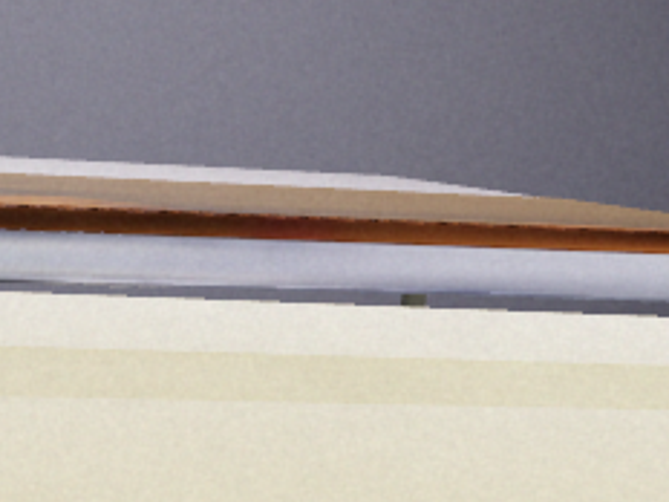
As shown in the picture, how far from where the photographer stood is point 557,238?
0.79m

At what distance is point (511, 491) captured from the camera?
0.16 m

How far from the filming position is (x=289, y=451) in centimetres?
16.9

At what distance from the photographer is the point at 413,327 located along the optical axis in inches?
11.87

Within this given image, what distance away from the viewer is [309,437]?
178 millimetres

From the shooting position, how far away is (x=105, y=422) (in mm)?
176

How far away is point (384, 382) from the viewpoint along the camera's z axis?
22.6 centimetres

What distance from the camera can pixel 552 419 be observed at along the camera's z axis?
205 mm

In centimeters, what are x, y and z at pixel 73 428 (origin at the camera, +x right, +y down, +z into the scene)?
(-4.0, 2.7, 17.1)

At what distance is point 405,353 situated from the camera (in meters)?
0.26

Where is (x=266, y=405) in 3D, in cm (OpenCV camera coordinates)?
(-1.2, 2.7, 19.8)
